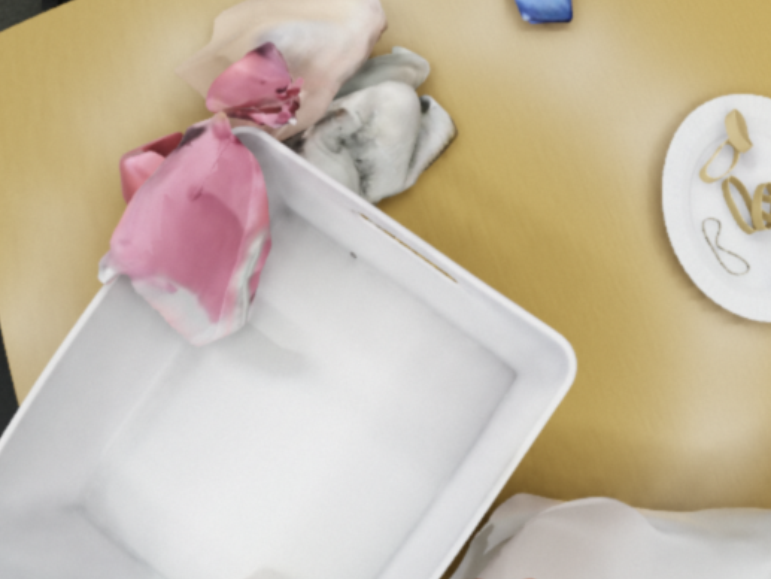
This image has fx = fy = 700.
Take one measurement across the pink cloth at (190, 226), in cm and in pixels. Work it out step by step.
Actual size ≈ 19.4 cm
Edges: (170, 323), (223, 70)
Apparent size = sqrt((223 - 170)^2 + (323 - 70)^2) = 258 px
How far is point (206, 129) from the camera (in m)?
0.444
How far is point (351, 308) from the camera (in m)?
0.598
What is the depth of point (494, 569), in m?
0.459
